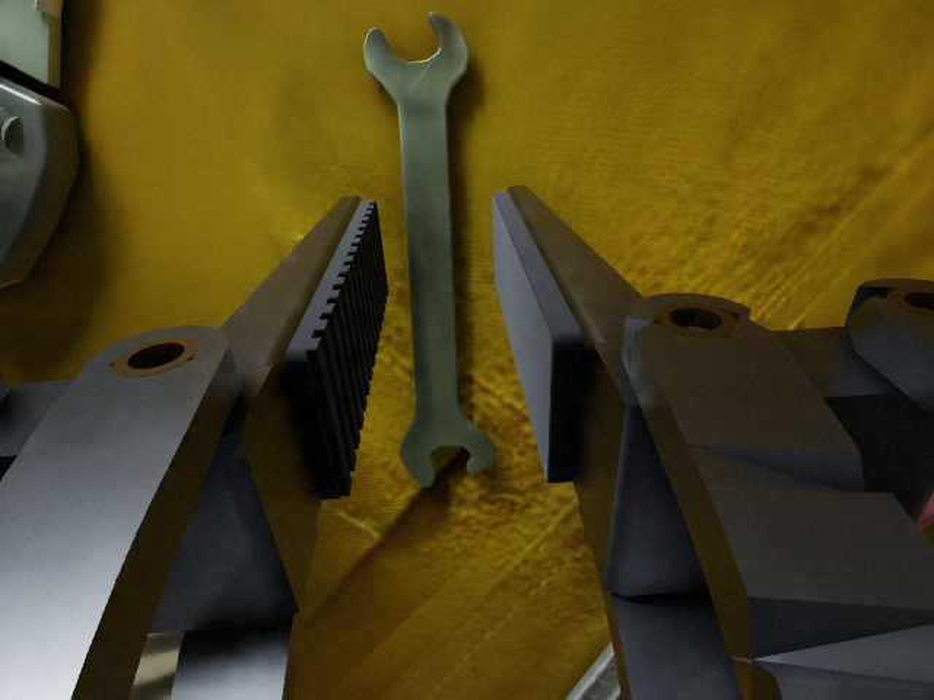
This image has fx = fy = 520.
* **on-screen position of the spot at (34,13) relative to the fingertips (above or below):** above
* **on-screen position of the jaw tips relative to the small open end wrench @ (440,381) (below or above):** above
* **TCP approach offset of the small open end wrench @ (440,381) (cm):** 1.2
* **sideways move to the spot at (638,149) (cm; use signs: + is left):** -5.1
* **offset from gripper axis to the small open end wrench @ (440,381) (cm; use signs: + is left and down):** [0.1, 4.1]
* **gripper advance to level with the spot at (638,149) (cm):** 3.1
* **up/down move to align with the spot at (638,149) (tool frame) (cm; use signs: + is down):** -1.4
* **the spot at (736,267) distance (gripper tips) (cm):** 8.5
